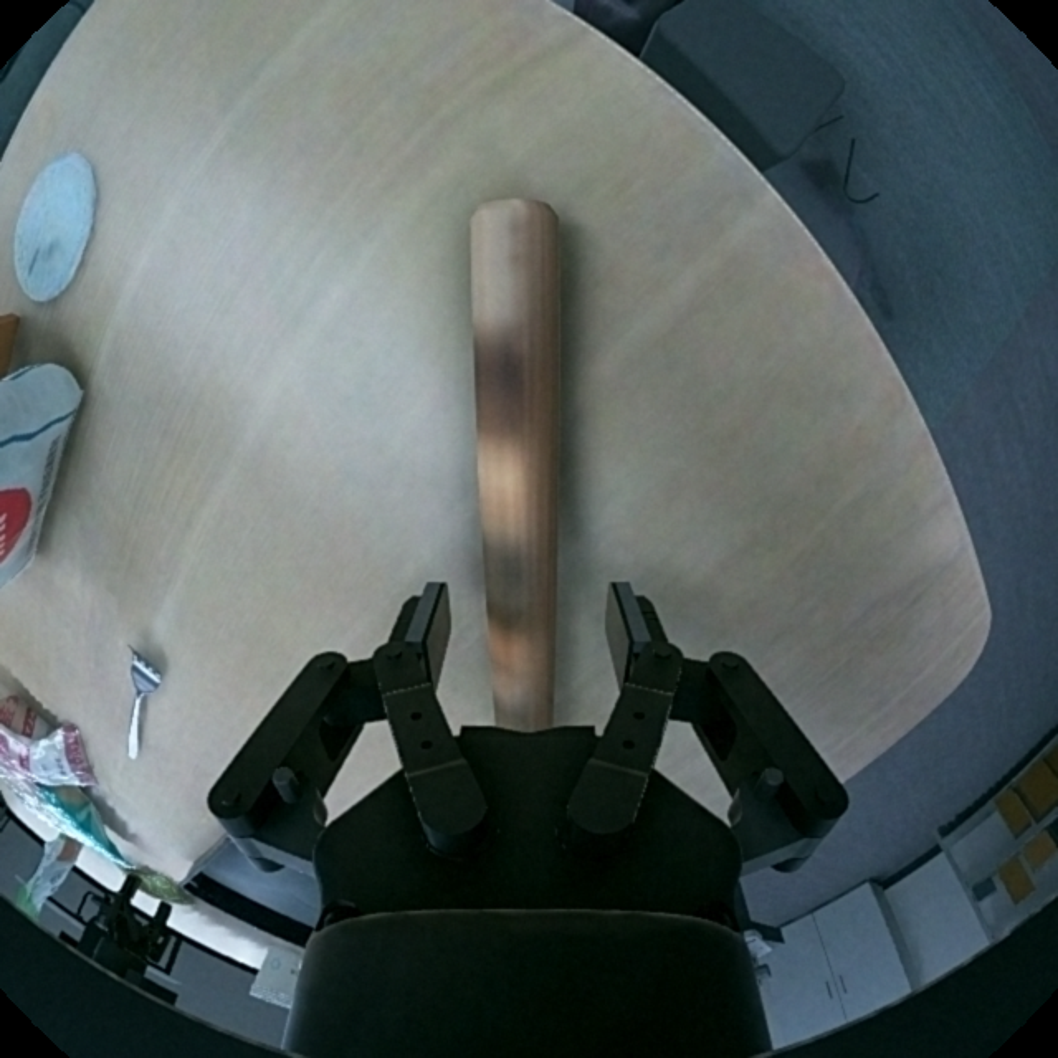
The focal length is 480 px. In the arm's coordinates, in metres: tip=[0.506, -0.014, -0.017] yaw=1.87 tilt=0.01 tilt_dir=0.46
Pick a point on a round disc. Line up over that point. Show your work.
Round disc: at (65, 258)
Where the gripper would land: (528, 572)
Error right in the image ≈ -0.217 m
Error up in the image ≈ 0.159 m
Image right, in the arm's axes = (cos(yaw), sin(yaw)) = (cos(1.87), sin(1.87)) = (-0.295, 0.956)
Image up, in the arm's axes = (-sin(yaw), cos(yaw)) = (-0.956, -0.295)
Move = error right × image right + error up × image up = -0.217 × (-0.295, 0.956) + 0.159 × (-0.956, -0.295) = (-0.088, -0.254) m
Goal = tip + move = (0.506, -0.014) + (-0.088, -0.254) = (0.418, -0.268) m
Distance to move = √((-0.088)² + (-0.254)²) = 0.269 m
Lined up before moving (within 0.02 m)? 0.269 ≥ 0.02, so no
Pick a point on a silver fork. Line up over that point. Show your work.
Silver fork: at (146, 678)
Where the gripper would land: (528, 572)
Error right in the image ≈ -0.239 m
Error up in the image ≈ -0.082 m
Image right, in the arm's axes = (cos(yaw), sin(yaw)) = (cos(1.87), sin(1.87)) = (-0.295, 0.956)
Image up, in the arm's axes = (-sin(yaw), cos(yaw)) = (-0.956, -0.295)
Move = error right × image right + error up × image up = -0.239 × (-0.295, 0.956) + (-0.082) × (-0.956, -0.295) = (0.149, -0.204) m
Goal = tip + move = (0.506, -0.014) + (0.149, -0.204) = (0.655, -0.218) m
Distance to move = √(0.149² + (-0.204)²) = 0.253 m
Lined up before moving (within 0.02 m)? 0.253 ≥ 0.02, so no
